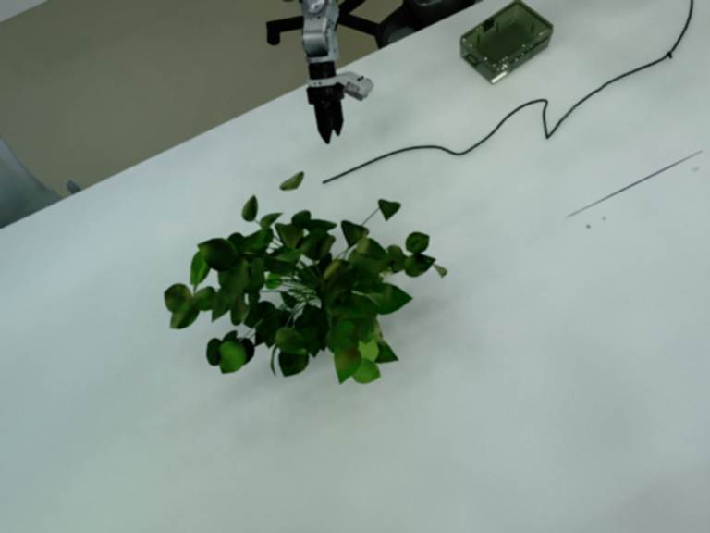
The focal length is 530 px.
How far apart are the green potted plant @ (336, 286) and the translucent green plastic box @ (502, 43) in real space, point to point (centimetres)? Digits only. 71.2
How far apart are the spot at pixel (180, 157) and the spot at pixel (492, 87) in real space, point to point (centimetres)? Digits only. 70.2
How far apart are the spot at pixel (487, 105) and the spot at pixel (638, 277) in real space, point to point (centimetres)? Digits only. 46.1
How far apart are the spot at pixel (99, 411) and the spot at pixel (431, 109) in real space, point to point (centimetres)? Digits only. 89.3
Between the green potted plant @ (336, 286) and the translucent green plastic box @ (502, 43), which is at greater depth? translucent green plastic box
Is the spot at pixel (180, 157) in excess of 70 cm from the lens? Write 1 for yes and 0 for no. 1
